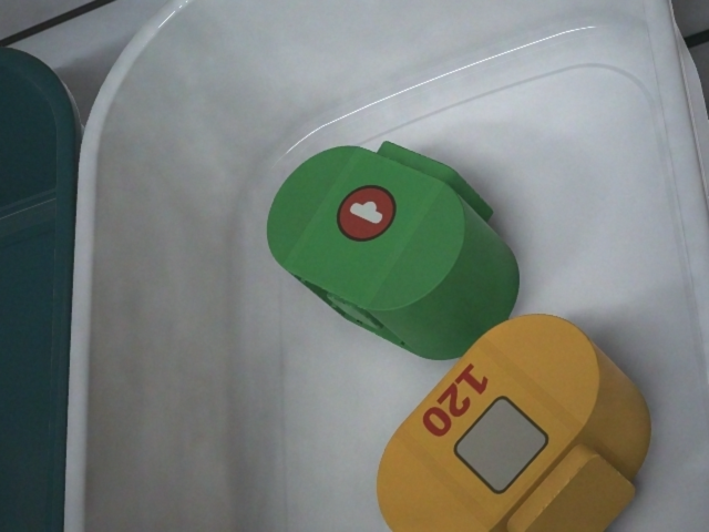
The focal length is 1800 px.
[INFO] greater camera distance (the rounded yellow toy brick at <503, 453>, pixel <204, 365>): Pixel <204, 365>.
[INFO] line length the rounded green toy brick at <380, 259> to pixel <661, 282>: 7 centimetres.
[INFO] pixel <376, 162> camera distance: 47 centimetres.
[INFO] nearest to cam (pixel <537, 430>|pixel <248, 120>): Pixel <537, 430>.
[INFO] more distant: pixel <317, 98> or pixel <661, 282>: Pixel <317, 98>.
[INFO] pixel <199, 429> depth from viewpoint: 48 centimetres.
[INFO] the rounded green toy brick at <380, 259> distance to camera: 45 centimetres.
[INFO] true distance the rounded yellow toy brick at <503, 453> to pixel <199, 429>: 10 centimetres.
